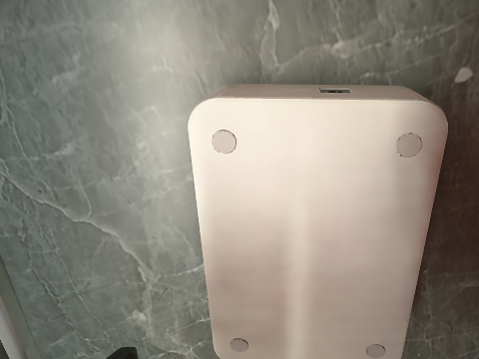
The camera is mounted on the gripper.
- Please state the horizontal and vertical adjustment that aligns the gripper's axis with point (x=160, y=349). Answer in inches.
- 2.6 in to the left / 2.0 in down.
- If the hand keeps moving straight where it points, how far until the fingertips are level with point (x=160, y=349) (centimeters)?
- 4.8 cm.
